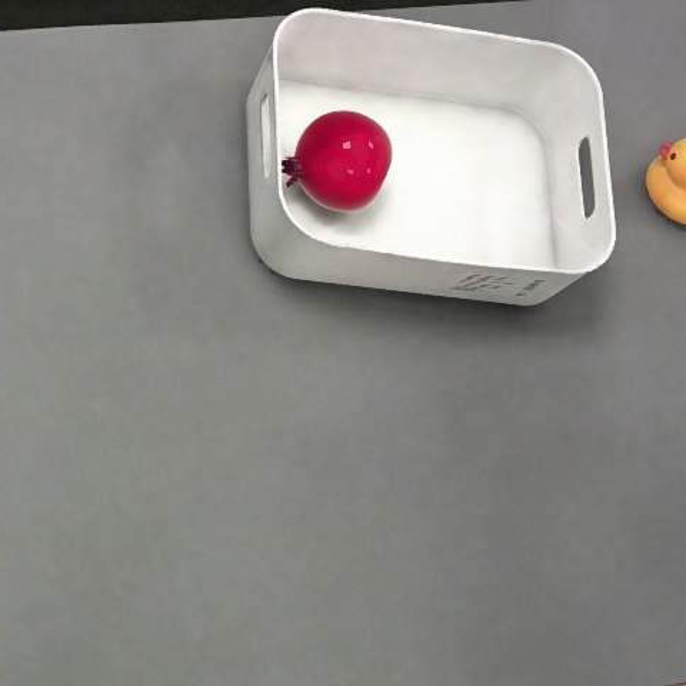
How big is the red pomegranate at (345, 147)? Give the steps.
Physical size: about 7.7 cm
Opposite edges: (316, 202), (364, 114)
Size in the image = sqrt((364 - 316)^2 + (202 - 114)^2) = 100 px
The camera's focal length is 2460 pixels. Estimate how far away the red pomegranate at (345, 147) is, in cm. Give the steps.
Distance from the camera = focal length * physical size / size in the image = 2460 * 7.7 / 100 = 189.4 cm
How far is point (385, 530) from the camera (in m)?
1.833
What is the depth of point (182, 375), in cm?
183.1
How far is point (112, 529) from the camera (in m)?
1.762
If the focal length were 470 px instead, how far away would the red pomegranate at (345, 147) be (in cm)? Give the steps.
Distance from the camera = focal length * physical size / size in the image = 470 * 7.7 / 100 = 36.2 cm
